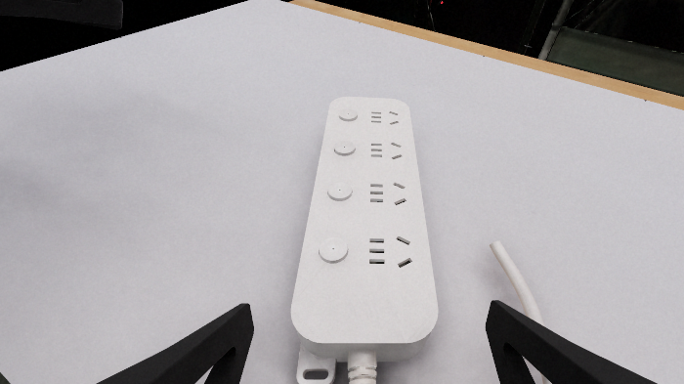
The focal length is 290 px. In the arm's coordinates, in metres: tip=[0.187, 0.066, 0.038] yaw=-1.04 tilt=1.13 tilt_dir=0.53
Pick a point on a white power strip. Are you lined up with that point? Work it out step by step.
White power strip: at (381, 287)
Spot straight below the gripper: (370, 332)
Offset right in the image ≈ 0.005 m
Offset up in the image ≈ 0.021 m
Image right, in the arm's axes = (cos(yaw), sin(yaw)) = (cos(-1.04), sin(-1.04)) = (0.506, -0.862)
Image up, in the arm's axes = (-sin(yaw), cos(yaw)) = (0.862, 0.506)
Move = offset right * image right + offset up * image up = 0.005 * (0.506, -0.862) + 0.021 * (0.862, 0.506) = (0.021, 0.006) m
New position = tip + move = (0.187, 0.066) + (0.021, 0.006) = (0.208, 0.072) m
Length of the move = sqrt(0.021^2 + 0.006^2) = 0.022 m
Lined up (within 0.02 m)? 0.022 >= 0.02, so no
